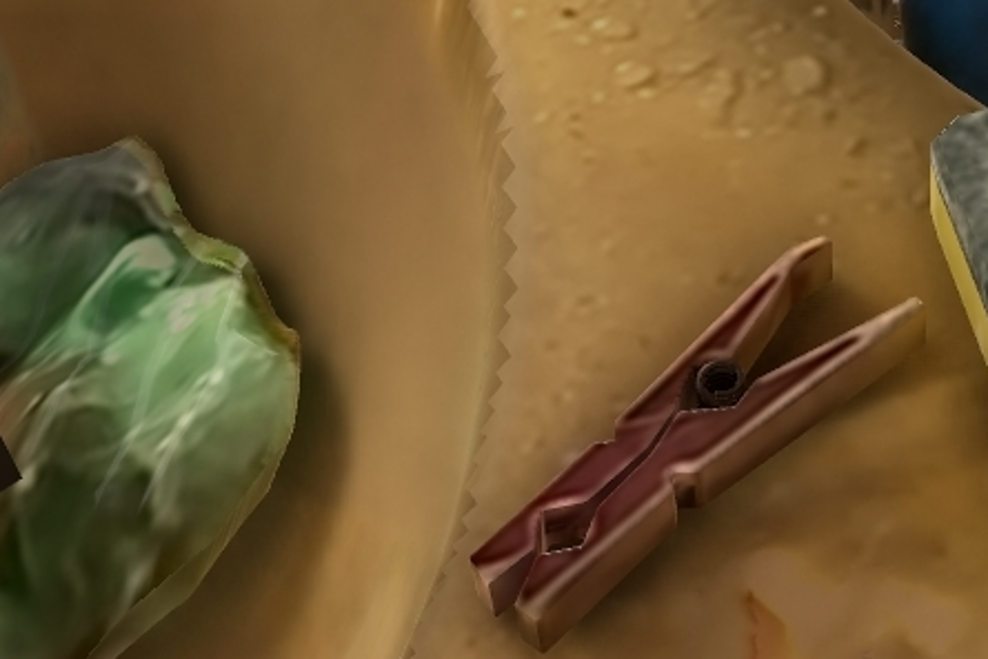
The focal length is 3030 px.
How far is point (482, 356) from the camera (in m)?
0.469
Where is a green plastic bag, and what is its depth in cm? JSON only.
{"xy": [112, 511], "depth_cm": 57.9}
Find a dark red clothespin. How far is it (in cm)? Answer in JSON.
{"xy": [624, 493], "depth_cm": 41.8}
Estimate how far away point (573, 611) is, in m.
0.415
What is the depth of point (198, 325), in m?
0.584
